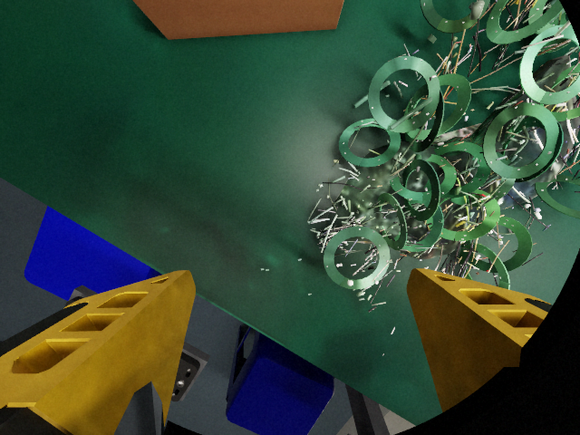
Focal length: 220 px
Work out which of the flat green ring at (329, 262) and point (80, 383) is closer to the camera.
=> point (80, 383)
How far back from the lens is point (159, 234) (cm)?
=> 30.5 cm
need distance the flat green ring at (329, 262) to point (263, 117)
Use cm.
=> 19.1 cm
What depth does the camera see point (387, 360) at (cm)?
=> 33.0 cm
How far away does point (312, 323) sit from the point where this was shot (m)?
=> 0.323 m
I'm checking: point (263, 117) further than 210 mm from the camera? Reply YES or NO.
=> YES
